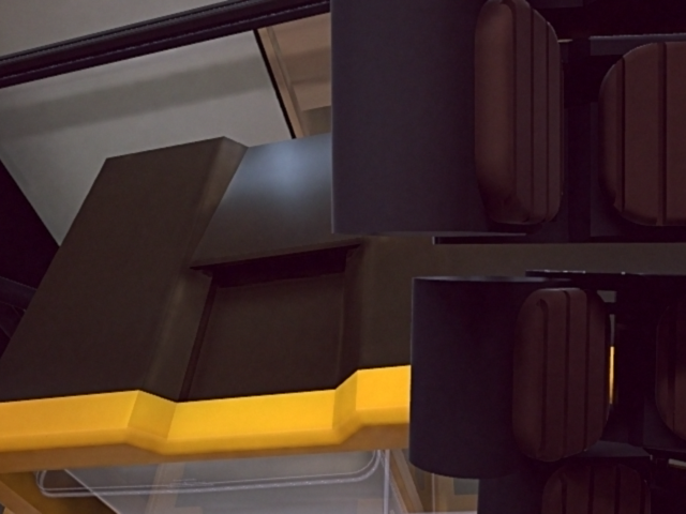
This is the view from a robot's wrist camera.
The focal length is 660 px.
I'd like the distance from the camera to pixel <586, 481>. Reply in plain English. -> From where the picture was taken, pixel <586, 481> is about 3.5 inches away.
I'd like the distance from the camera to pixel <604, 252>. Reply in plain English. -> From where the picture was taken, pixel <604, 252> is about 7.5 inches away.
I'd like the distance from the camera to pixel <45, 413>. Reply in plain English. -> From where the picture was taken, pixel <45, 413> is about 7.8 inches away.
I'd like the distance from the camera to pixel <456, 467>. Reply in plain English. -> From where the picture was taken, pixel <456, 467> is about 2.5 inches away.
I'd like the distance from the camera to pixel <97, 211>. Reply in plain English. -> From where the picture was taken, pixel <97, 211> is about 10.7 inches away.
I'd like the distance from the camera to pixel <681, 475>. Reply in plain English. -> From where the picture was taken, pixel <681, 475> is about 3.9 inches away.
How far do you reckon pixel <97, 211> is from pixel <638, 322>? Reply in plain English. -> In the real scene, pixel <97, 211> and pixel <638, 322> are separated by 9.2 inches, point to point.
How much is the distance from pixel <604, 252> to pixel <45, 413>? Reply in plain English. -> Measured in 3D, the distance from pixel <604, 252> to pixel <45, 413> is 6.8 inches.
